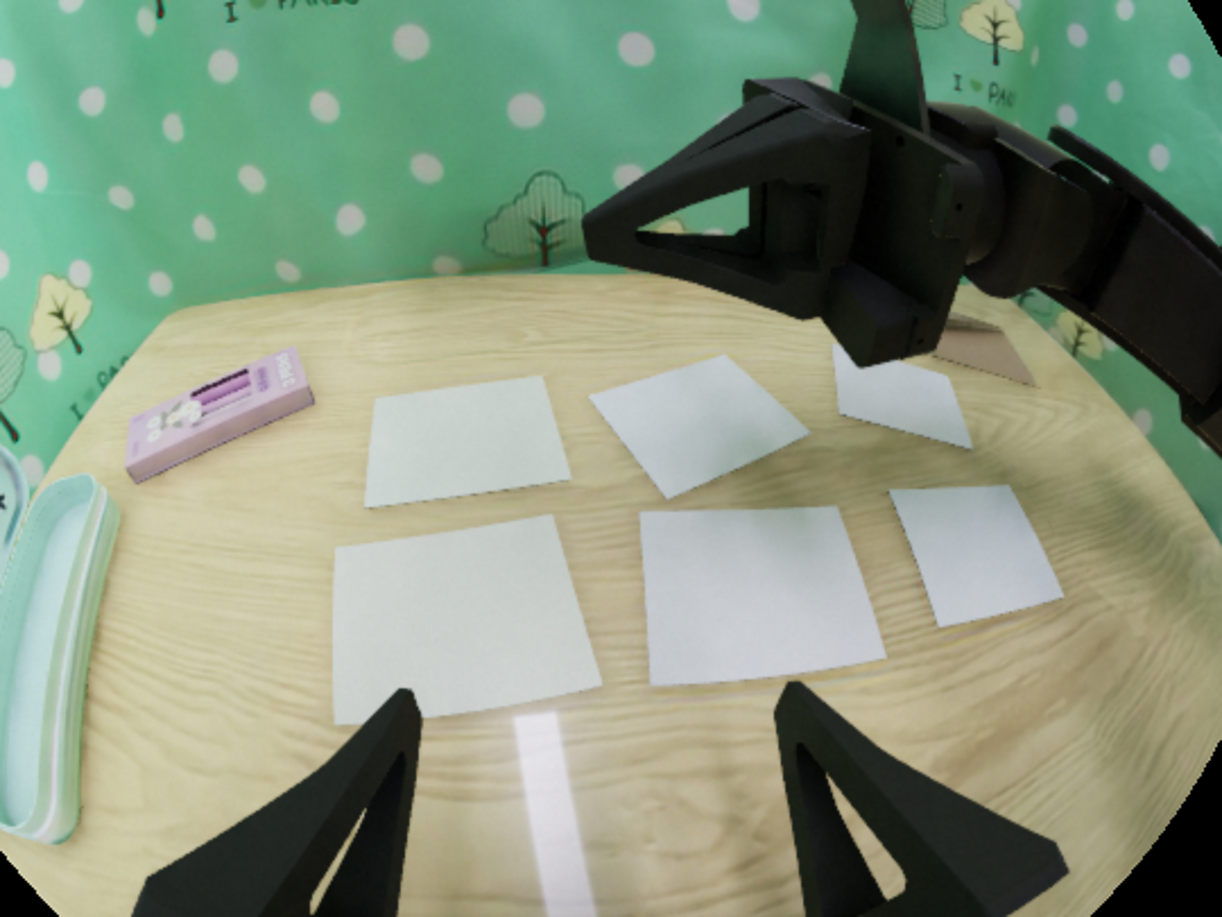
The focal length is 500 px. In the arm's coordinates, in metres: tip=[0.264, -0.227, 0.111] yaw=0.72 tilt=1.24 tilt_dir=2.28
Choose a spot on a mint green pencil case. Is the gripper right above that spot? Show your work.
Mint green pencil case: at (50, 558)
Going straight down, the gripper lands at: (589, 760)
Gap right in the picture ~ -0.339 m
Gap up in the picture ~ 0.046 m
Picture right, in the arm's axes = (cos(yaw), sin(yaw)) = (cos(0.72), sin(0.72)) = (0.752, 0.659)
Picture up, in the arm's axes = (-sin(yaw), cos(yaw)) = (-0.659, 0.752)
Move = gap right * picture right + gap up * picture up = -0.339 * (0.752, 0.659) + 0.046 * (-0.659, 0.752) = (-0.285, -0.189) m
New position = tip + move = (0.264, -0.227) + (-0.285, -0.189) = (-0.021, -0.416) m
Distance to move = sqrt((-0.285)**2 + (-0.189)**2) = 0.342 m
Lined up (within 0.02 m)? 0.342 >= 0.02, so no
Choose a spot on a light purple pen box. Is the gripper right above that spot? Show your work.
Light purple pen box: at (170, 433)
Going straight down, the gripper lands at: (589, 760)
Gap right in the picture ~ -0.265 m
Gap up in the picture ~ 0.148 m
Picture right, in the arm's axes = (cos(yaw), sin(yaw)) = (cos(0.72), sin(0.72)) = (0.752, 0.659)
Picture up, in the arm's axes = (-sin(yaw), cos(yaw)) = (-0.659, 0.752)
Move = gap right * picture right + gap up * picture up = -0.265 * (0.752, 0.659) + 0.148 * (-0.659, 0.752) = (-0.297, -0.063) m
New position = tip + move = (0.264, -0.227) + (-0.297, -0.063) = (-0.033, -0.290) m
Distance to move = sqrt((-0.297)**2 + (-0.063)**2) = 0.304 m
Lined up (within 0.02 m)? 0.304 >= 0.02, so no
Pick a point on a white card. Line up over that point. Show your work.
White card: at (795, 567)
Going straight down, the gripper lands at: (589, 760)
Gap right in the picture ~ 0.100 m
Gap up in the picture ~ 0.082 m
Picture right, in the arm's axes = (cos(yaw), sin(yaw)) = (cos(0.72), sin(0.72)) = (0.752, 0.659)
Picture up, in the arm's axes = (-sin(yaw), cos(yaw)) = (-0.659, 0.752)
Move = gap right * picture right + gap up * picture up = 0.100 * (0.752, 0.659) + 0.082 * (-0.659, 0.752) = (0.021, 0.128) m
New position = tip + move = (0.264, -0.227) + (0.021, 0.128) = (0.285, -0.099) m
Distance to move = sqrt(0.021**2 + 0.128**2) = 0.130 m
Lined up before the move (within 0.02 m)? 0.130 >= 0.02, so no
